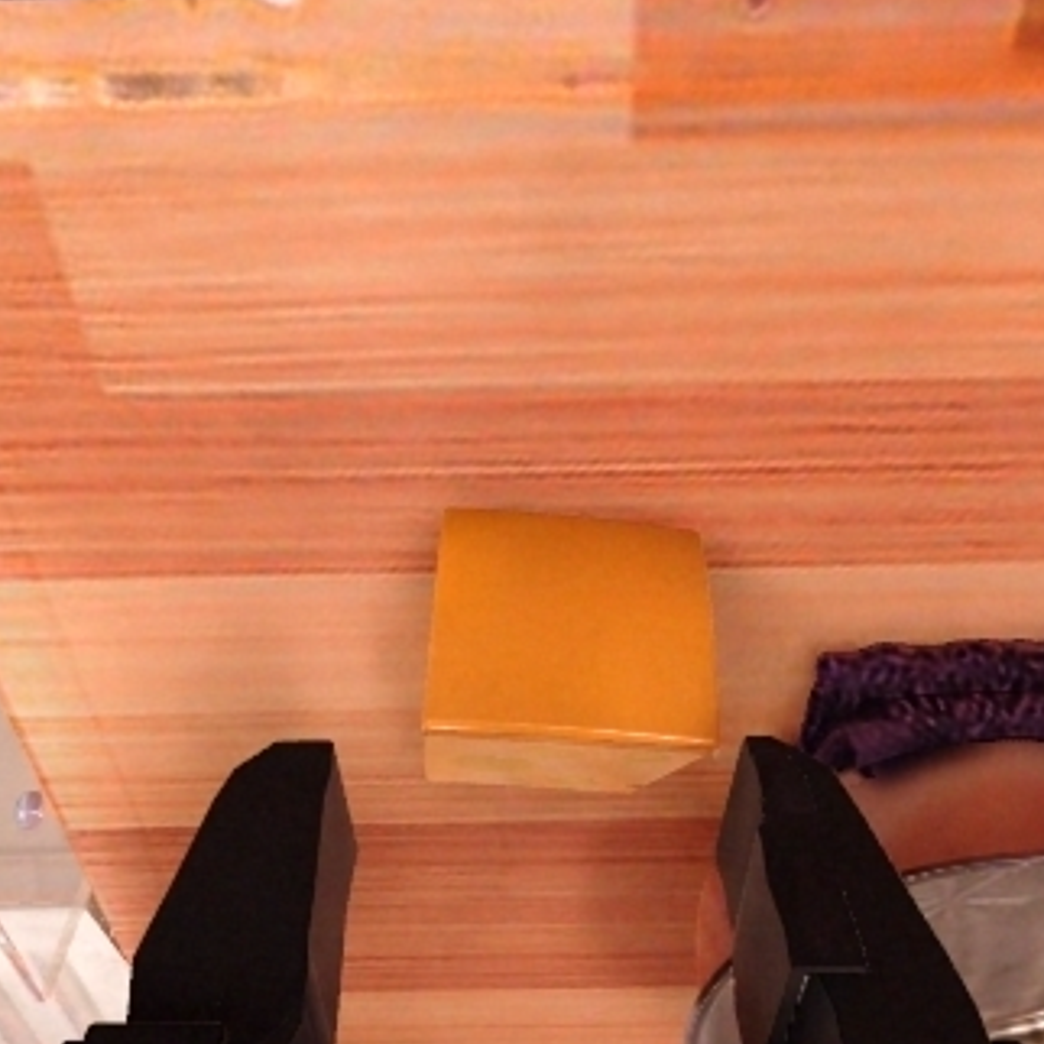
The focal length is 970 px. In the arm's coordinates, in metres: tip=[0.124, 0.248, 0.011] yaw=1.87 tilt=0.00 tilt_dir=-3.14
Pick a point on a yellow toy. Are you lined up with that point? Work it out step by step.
Yellow toy: pixel (533, 607)
Going straight down, the gripper lands at: (539, 745)
Gap right in the picture ≈ -0.002 m
Gap up in the picture ≈ 0.015 m
Picture right, in the arm's axes = (cos(yaw), sin(yaw)) = (cos(1.87), sin(1.87)) = (-0.295, 0.956)
Picture up, in the arm's axes = (-sin(yaw), cos(yaw)) = (-0.956, -0.295)
Move = gap right × picture right + gap up × picture up = -0.002 × (-0.295, 0.956) + 0.015 × (-0.956, -0.295) = (-0.014, -0.006) m
New position = tip + move = (0.124, 0.248) + (-0.014, -0.006) = (0.110, 0.242) m
Distance to move = √((-0.014)² + (-0.006)²) = 0.015 m
Lined up (within 0.02 m)? 0.015 < 0.02, so yes
